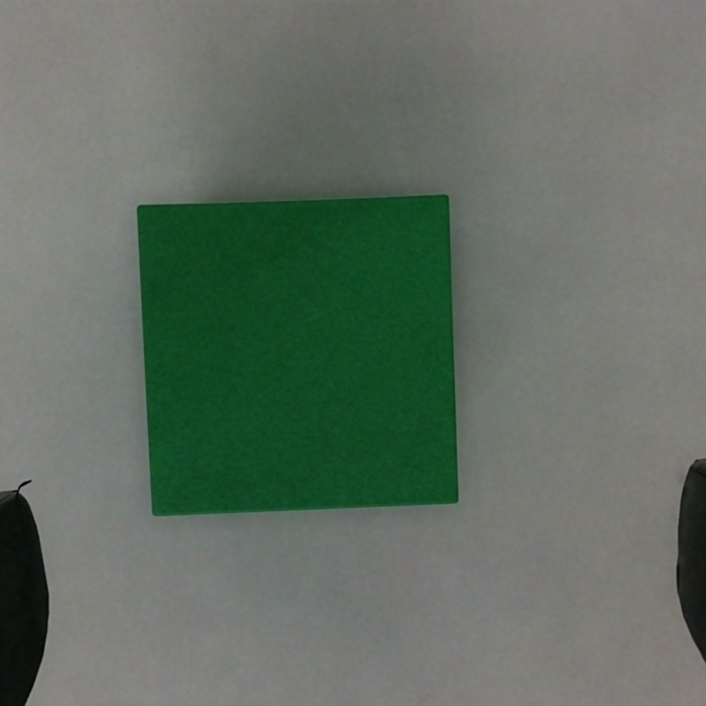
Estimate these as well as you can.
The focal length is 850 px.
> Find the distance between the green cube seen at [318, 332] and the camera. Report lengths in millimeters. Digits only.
136
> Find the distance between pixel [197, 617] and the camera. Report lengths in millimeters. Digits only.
188
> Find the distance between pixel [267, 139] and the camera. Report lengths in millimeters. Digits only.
183
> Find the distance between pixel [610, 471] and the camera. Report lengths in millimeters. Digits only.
189
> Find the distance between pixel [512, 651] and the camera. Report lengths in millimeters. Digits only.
191
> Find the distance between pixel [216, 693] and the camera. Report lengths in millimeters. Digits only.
189
